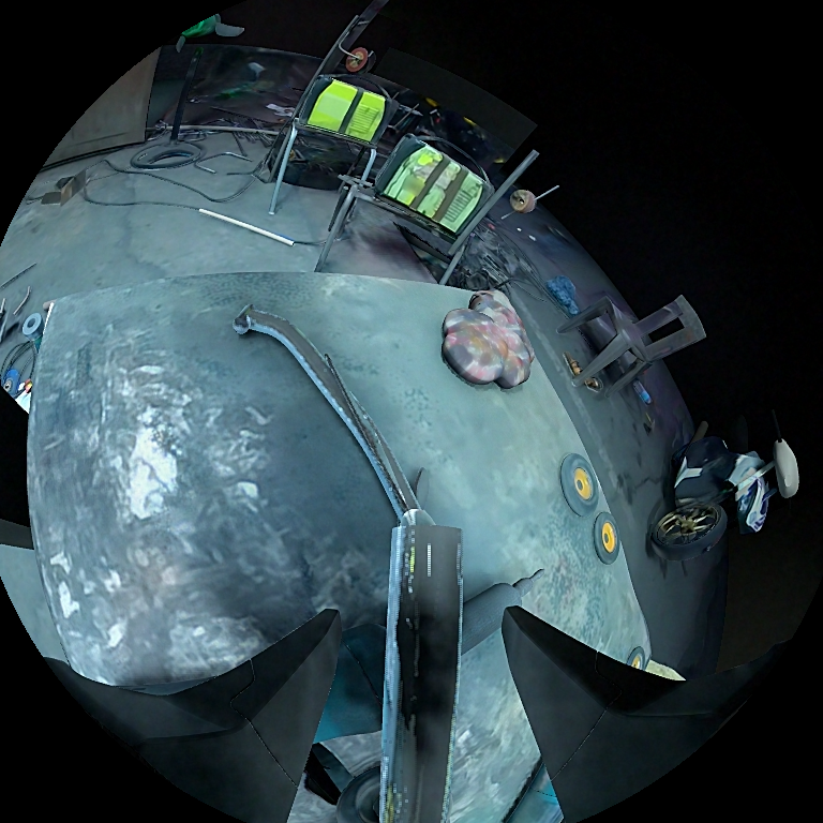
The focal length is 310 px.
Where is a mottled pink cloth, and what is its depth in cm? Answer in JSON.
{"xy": [490, 324], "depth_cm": 37.1}
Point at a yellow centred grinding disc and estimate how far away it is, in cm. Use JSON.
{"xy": [575, 500], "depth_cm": 36.0}
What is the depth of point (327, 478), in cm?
23.1
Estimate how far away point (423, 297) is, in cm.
40.3
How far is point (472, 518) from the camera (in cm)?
28.2
